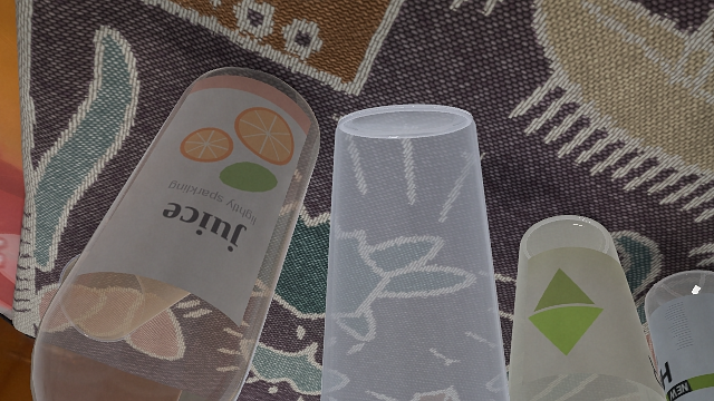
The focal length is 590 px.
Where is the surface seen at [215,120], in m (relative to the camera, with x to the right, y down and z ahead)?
(-0.067, -0.038, 0.281)

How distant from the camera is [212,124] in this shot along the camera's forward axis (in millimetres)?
279

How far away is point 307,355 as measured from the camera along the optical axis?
20.80 inches

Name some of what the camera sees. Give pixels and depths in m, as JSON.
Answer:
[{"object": "frosted plastic cup", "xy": [397, 158], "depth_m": 0.185}, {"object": "clear juice bottle", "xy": [224, 246], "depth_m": 0.239}]

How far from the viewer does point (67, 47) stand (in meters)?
0.32

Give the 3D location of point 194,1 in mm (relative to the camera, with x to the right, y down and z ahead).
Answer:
(-82, -100, 298)

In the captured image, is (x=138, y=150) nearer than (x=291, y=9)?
No

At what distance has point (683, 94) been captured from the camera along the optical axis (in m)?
0.29

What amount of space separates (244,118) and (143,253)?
0.09m

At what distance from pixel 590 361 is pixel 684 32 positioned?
0.16 meters

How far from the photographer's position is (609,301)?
0.30 m

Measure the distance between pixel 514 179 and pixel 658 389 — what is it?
0.435ft

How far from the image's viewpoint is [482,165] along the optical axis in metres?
0.34

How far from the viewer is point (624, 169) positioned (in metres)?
0.33

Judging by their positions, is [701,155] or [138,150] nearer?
[701,155]

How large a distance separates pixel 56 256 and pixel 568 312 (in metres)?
0.38

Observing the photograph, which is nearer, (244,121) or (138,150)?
(244,121)

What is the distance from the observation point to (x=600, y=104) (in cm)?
30.3
